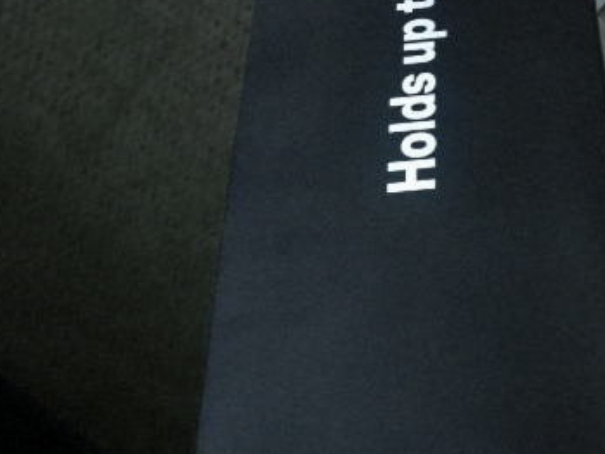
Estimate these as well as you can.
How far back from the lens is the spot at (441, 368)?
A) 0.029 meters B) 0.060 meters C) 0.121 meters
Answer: C
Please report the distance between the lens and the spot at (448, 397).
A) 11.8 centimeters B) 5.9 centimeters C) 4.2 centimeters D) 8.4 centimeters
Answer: A
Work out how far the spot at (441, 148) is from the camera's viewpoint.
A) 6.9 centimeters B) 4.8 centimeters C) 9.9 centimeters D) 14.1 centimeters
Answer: D
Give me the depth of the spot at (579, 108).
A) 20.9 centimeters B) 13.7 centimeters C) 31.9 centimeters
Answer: B
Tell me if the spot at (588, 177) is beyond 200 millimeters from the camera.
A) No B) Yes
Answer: A
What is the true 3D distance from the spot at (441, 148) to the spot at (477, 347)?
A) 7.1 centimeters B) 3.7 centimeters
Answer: B
